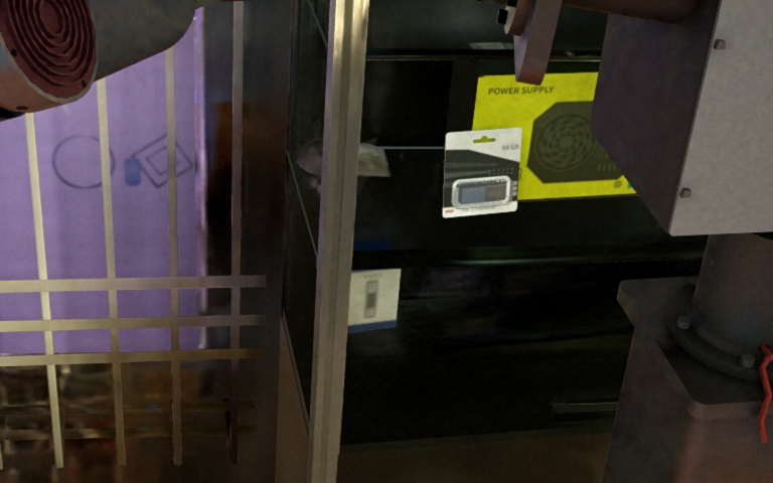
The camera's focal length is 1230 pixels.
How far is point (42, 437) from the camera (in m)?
2.011
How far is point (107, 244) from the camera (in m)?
1.781
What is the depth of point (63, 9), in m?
0.537
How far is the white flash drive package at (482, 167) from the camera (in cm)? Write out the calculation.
Actual span ≈ 11.0 cm
Opposite edges: (482, 130), (482, 214)
Span in the image = 214 - 130 = 84 px
Depth = focal length · actual span / span in the image = 1230 · 11.0 / 84 = 161.1 cm
